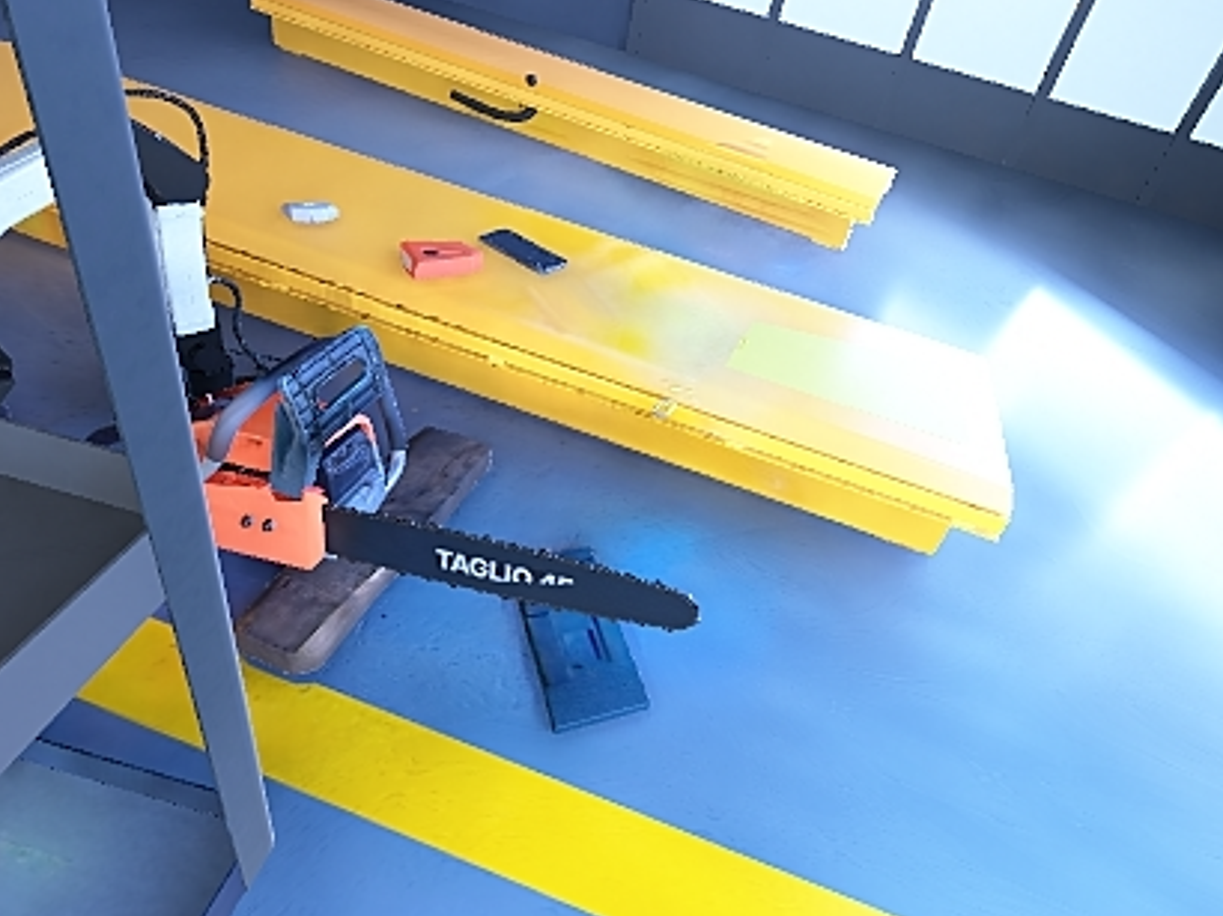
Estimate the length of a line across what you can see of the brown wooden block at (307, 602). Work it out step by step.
True size ≈ 11.5 cm
Edges: (275, 576), (346, 635)
Size in pixels = sqrt((346 - 275)^2 + (635 - 576)^2) = 92 px
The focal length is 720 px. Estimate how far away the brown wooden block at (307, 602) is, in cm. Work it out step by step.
Distance from the camera = focal length * true size / size in pixels = 720 * 11.5 / 92 = 90.0 cm
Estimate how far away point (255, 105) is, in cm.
218.1
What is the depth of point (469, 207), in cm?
148.9
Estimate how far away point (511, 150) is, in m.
2.358
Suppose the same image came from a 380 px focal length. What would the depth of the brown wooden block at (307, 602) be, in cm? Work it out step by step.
Distance from the camera = focal length * true size / size in pixels = 380 * 11.5 / 92 = 47.5 cm
